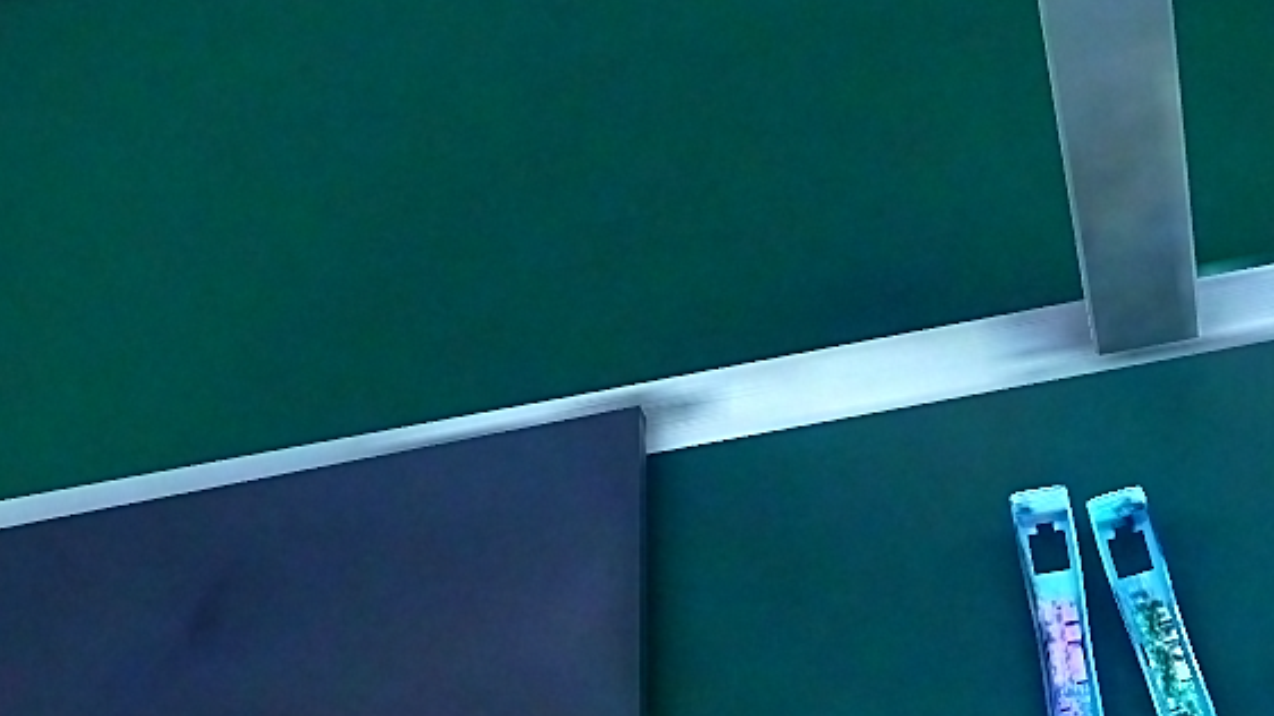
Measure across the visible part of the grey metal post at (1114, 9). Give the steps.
Real size: about 5.4 cm
Endpoints: (1040, 18), (1171, 3)
Size in pixels = sqrt((1171 - 1040)^2 + (18 - 3)^2) = 132 px
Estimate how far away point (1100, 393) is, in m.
1.069
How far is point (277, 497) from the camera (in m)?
1.118
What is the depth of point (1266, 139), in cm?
115.0
